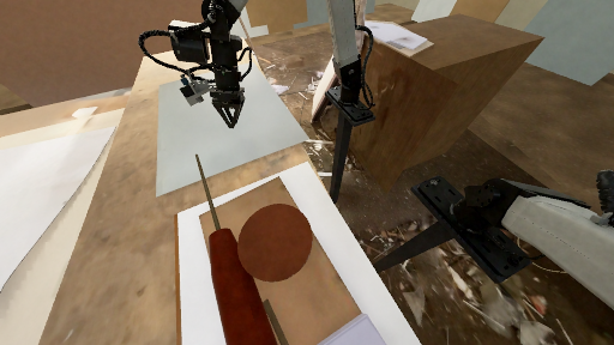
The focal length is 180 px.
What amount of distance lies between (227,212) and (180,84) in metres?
0.729

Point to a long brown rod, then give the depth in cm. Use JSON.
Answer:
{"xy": [283, 339], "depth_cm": 23.5}

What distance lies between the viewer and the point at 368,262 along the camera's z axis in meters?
0.300

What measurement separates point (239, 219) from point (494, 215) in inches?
16.23

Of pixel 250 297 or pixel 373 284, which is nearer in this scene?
pixel 250 297

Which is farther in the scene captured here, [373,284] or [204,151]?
[204,151]

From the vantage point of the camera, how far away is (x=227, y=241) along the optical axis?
11.00 inches

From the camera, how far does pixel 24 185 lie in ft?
2.038

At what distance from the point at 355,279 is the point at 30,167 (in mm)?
1200

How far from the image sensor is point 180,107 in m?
0.666

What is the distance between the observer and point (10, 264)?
448mm

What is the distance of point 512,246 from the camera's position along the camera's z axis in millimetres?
326

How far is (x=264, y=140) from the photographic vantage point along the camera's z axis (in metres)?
0.539

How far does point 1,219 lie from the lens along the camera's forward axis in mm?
539

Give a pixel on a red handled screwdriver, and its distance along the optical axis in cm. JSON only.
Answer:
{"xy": [228, 283], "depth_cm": 23.8}

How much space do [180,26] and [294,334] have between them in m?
0.579

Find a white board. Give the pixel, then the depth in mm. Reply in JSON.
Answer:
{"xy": [318, 211], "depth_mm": 359}

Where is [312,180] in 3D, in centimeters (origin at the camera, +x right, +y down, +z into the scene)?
(1.2, 1.8, 40.4)

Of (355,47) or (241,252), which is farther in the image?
(355,47)

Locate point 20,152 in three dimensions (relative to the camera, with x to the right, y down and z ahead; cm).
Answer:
(-115.9, -8.0, 72.2)
